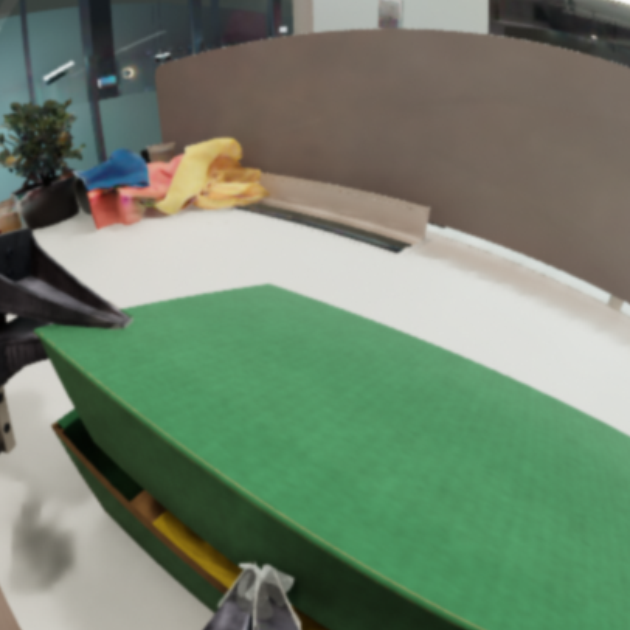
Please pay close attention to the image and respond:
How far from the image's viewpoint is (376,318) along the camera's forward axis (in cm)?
38.8

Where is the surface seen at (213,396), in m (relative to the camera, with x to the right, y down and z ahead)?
(-0.030, 0.024, 0.111)

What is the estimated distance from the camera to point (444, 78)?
500mm

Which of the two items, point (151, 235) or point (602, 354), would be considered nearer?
point (602, 354)

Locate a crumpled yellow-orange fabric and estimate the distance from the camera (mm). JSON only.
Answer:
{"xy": [211, 176], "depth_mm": 737}

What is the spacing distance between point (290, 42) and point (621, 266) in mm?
655

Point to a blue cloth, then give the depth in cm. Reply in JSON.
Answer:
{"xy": [118, 166], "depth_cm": 66.0}

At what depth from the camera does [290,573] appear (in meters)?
0.081

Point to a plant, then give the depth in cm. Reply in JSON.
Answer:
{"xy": [47, 202], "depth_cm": 68.4}

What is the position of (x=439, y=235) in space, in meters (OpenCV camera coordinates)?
(0.208, -0.138, 0.628)

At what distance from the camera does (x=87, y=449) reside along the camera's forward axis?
16.2 cm

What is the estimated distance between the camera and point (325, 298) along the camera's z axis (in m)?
0.419

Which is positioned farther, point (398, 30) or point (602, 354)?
point (398, 30)

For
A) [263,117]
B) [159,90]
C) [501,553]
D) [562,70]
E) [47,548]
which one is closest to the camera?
[501,553]

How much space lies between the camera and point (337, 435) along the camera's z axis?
0.345 feet

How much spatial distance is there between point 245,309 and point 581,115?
52.1 centimetres

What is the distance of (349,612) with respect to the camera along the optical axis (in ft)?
0.240

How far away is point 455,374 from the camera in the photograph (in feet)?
0.566

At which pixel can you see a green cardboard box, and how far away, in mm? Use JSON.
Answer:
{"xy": [446, 498], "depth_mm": 87}

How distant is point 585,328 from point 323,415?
17.63 inches

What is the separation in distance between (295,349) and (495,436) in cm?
8.5
